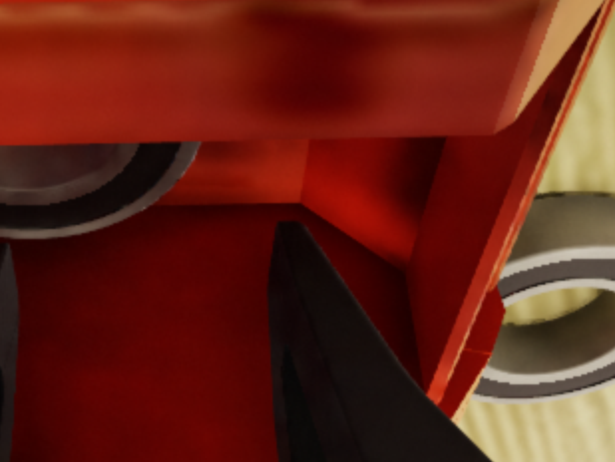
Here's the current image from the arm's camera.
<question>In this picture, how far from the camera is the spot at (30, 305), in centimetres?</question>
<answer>Around 14.8 cm</answer>
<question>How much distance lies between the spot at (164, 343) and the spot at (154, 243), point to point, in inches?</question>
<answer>Around 0.8 in</answer>
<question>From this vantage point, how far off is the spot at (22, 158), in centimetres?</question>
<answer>Around 14.3 cm</answer>
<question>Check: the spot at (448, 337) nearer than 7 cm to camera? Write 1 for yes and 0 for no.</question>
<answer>0</answer>
